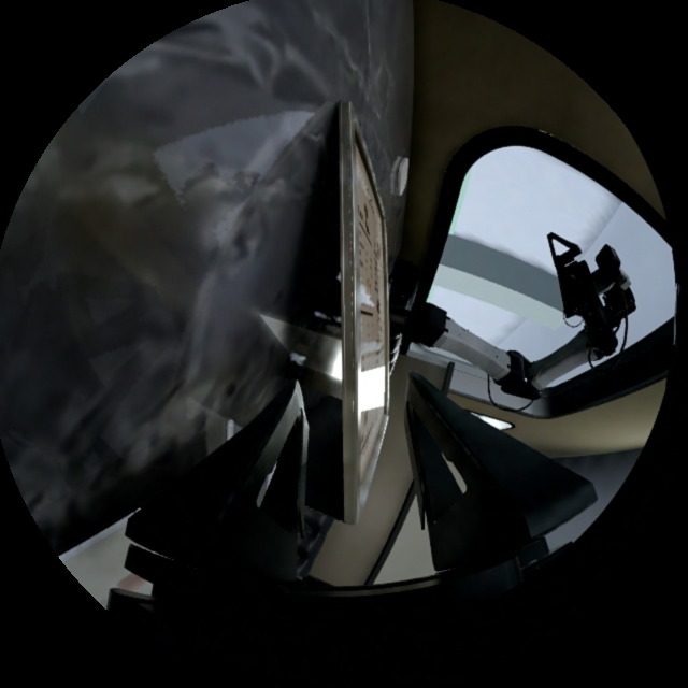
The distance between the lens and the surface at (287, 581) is 5.4 centimetres.
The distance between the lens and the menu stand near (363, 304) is 17.7 centimetres.
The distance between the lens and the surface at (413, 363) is 132.8 centimetres.
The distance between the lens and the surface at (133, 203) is 4.6 centimetres.
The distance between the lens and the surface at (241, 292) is 11.5 centimetres.
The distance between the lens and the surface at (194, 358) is 9.5 centimetres.
